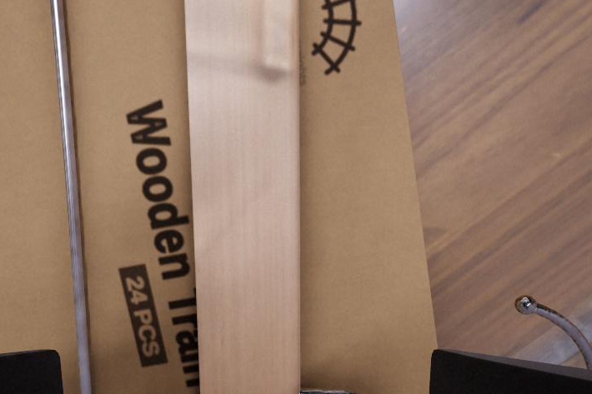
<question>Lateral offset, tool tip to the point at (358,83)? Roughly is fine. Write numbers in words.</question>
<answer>right: one inch</answer>
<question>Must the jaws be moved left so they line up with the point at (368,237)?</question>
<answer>nope</answer>
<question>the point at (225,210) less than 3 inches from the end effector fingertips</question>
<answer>yep</answer>
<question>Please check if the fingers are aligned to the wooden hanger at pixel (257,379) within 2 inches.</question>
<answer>yep</answer>
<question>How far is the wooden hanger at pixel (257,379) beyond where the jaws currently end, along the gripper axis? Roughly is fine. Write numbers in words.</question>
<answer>two inches</answer>
